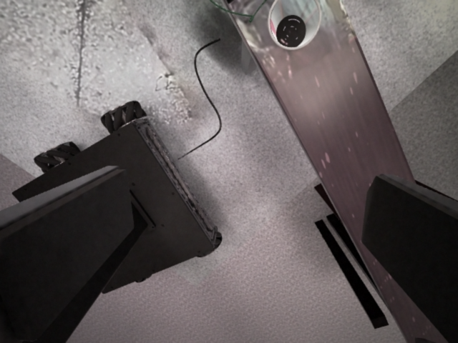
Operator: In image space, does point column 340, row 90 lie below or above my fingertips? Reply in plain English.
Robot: Point column 340, row 90 appears above the fingertips in the image.
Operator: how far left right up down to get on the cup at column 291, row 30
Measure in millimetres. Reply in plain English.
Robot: The offset is 77 millimeters right and 147 millimeters up.
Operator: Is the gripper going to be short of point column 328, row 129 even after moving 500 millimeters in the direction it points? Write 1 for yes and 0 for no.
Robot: 0
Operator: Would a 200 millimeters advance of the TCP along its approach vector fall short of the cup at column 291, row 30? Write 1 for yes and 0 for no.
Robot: 1
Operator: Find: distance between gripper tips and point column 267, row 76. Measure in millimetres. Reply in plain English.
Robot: Estimated at 366 millimeters.
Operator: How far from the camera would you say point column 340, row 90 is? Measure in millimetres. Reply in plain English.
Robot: It's 388 millimeters away.
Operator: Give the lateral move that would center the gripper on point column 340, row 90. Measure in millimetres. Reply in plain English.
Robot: About 173 millimeters right, I think.
